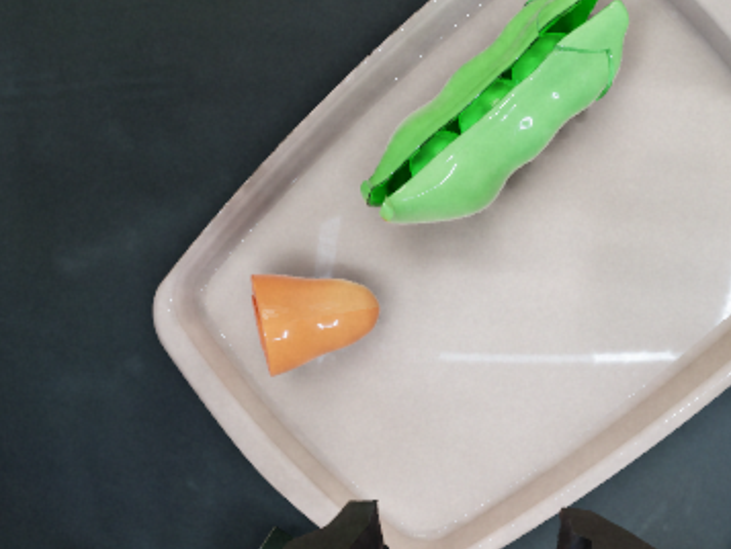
Which is closer: the spot at (115, 222), the orange carrot seen at (281, 306)?
(A) the spot at (115, 222)
(B) the orange carrot seen at (281, 306)
(B)
Looking at this photo, is the spot at (295, 252) farther from the camera than the green vegetable seen at (488, 138)?
(A) No
(B) Yes
(B)
I need to know which is nearer the camera, the spot at (451, 293) or the spot at (148, 300).
(A) the spot at (451, 293)
(B) the spot at (148, 300)
(A)
Distance of the spot at (148, 209) from the lens?
(A) 18.1 inches
(B) 76.6 inches
(C) 37.2 inches
(D) 8.8 inches
(D)
What's the camera depth reading for the spot at (674, 197)?
(A) 14.6 inches
(B) 6.7 inches
(B)
